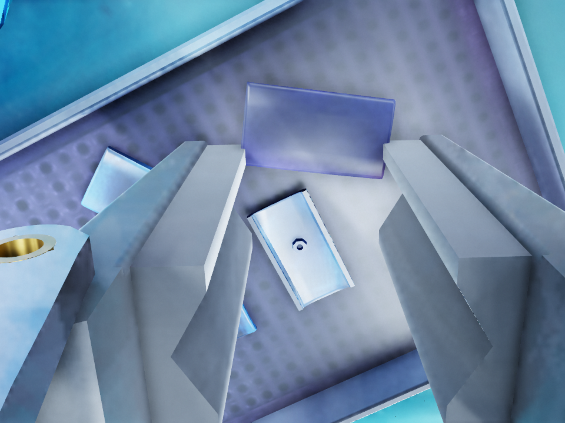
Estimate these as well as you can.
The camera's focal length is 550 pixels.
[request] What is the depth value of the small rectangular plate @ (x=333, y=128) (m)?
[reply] about 0.10 metres
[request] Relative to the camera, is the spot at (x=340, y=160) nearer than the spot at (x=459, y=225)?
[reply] no
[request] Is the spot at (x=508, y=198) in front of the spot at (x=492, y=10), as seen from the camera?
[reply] yes
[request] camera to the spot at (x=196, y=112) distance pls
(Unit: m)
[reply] about 0.12 metres
